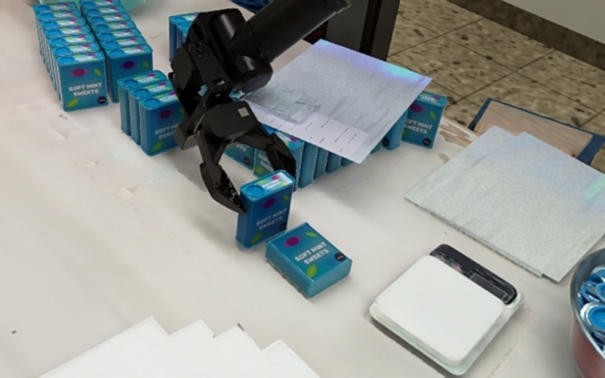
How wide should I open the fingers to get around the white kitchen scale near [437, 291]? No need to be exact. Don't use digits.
fifteen centimetres

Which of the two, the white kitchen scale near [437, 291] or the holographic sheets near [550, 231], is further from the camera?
the holographic sheets

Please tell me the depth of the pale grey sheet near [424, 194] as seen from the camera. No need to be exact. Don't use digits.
one hundred fifteen centimetres

